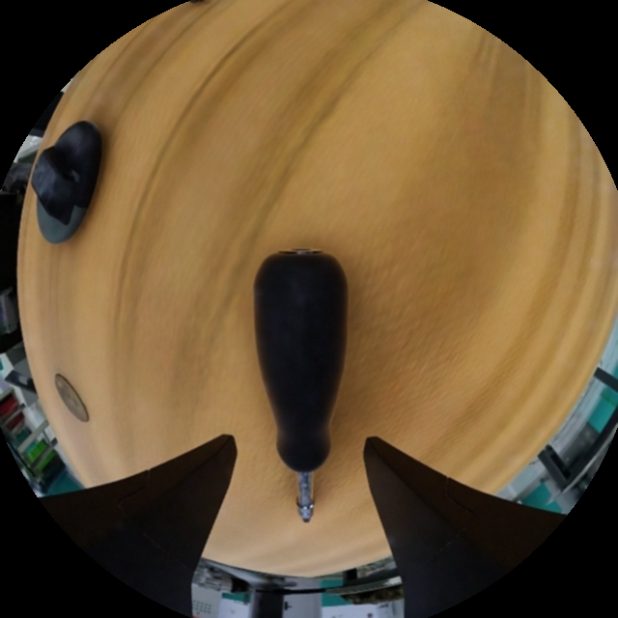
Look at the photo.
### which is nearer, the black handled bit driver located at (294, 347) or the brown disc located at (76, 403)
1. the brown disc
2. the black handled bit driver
2. the black handled bit driver

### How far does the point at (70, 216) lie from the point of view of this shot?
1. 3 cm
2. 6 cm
2. 6 cm

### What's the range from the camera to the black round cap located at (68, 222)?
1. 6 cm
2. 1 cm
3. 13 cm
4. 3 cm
1. 6 cm

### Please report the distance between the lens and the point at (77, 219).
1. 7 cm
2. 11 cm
1. 7 cm

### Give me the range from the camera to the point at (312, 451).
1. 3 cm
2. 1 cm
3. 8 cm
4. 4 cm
3. 8 cm

